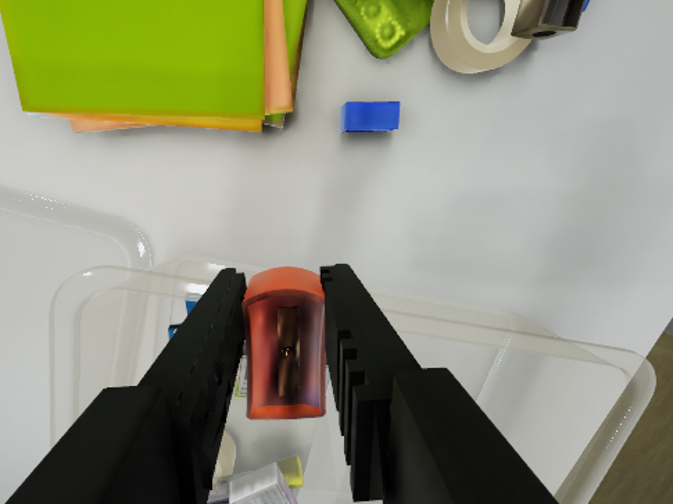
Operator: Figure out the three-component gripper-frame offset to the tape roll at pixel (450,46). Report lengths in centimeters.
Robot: 7.4 cm right, 8.1 cm up, 7.0 cm forward
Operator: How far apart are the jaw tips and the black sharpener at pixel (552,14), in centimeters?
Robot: 15.2 cm
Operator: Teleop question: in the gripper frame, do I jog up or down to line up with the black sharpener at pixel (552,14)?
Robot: up
